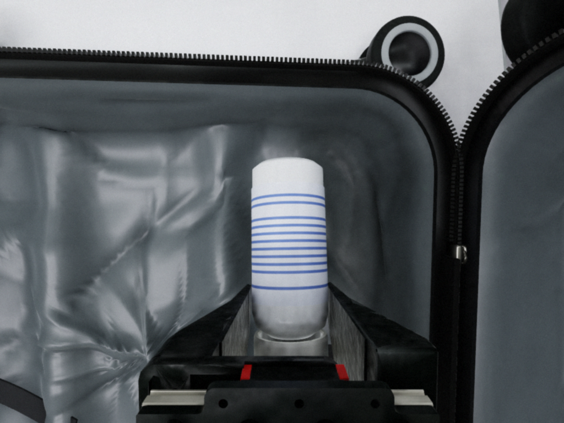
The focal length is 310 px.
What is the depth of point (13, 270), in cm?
23.9
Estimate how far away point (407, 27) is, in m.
0.215
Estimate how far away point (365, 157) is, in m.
0.246
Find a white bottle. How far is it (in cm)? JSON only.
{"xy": [299, 278], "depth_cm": 15.1}
